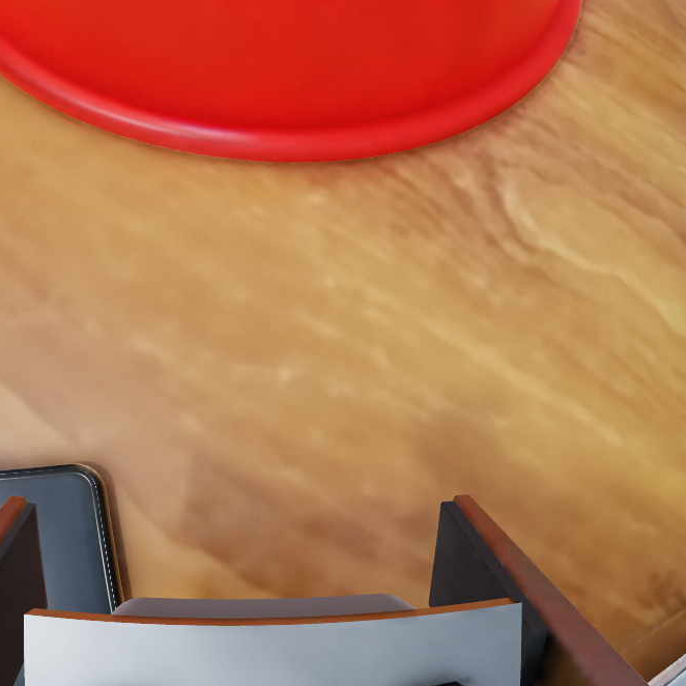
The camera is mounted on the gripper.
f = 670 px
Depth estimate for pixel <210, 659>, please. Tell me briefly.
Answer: Its depth is about 32 millimeters.
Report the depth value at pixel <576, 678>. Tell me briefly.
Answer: The camera is 89 millimeters from pixel <576, 678>.
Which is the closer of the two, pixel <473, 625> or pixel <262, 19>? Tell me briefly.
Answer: Pixel <473, 625> is nearer the lens.
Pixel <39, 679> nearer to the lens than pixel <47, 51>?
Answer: yes
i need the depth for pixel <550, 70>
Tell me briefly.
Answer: Looks like 315 millimeters.
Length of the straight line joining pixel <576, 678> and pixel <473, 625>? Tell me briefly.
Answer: Estimated: 70 millimeters.
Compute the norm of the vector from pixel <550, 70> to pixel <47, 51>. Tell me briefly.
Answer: Estimated: 247 millimeters.
